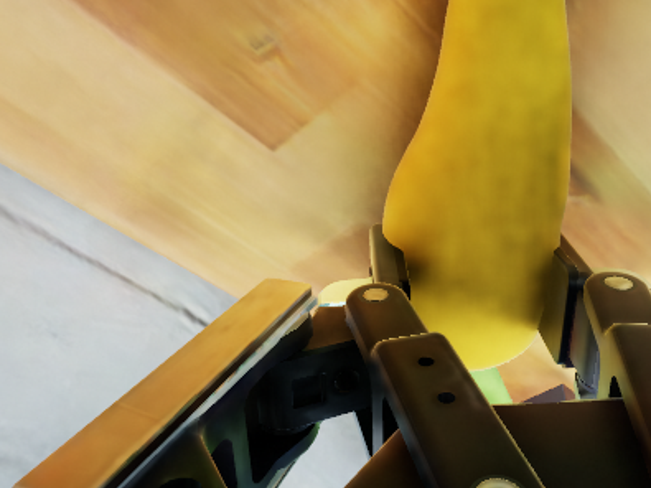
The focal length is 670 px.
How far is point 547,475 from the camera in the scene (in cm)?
8.3

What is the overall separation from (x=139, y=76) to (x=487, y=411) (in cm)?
10.5

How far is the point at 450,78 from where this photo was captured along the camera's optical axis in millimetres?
124

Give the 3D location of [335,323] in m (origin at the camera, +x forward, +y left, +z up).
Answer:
(0.128, -0.002, -0.015)

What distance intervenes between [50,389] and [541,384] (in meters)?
0.158

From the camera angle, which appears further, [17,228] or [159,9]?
[17,228]

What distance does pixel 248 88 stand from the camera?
0.148m

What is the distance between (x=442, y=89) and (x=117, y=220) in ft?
0.315

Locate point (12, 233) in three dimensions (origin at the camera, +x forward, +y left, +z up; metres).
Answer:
(0.161, 0.073, 0.003)

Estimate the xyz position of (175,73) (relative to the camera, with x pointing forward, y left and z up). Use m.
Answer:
(0.146, 0.033, 0.037)

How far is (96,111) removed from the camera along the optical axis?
6.08 inches

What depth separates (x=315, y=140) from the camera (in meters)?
0.158

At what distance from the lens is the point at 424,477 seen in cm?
8.1

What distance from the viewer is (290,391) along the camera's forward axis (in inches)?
4.74

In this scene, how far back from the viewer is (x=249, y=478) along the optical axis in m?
0.111

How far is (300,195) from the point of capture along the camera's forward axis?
17.0 centimetres

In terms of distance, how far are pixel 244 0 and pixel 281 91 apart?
22 mm

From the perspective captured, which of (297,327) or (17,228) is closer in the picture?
(297,327)

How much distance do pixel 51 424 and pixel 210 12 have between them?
93 mm

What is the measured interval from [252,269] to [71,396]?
0.059 m
